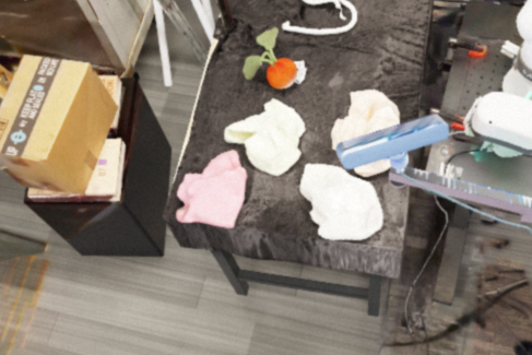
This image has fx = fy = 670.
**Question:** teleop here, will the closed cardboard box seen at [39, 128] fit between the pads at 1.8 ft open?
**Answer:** yes

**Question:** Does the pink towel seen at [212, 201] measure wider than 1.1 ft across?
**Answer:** no

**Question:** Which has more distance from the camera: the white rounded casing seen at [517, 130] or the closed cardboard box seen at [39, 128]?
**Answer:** the closed cardboard box

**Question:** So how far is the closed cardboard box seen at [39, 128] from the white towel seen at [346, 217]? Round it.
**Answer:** 3 ft

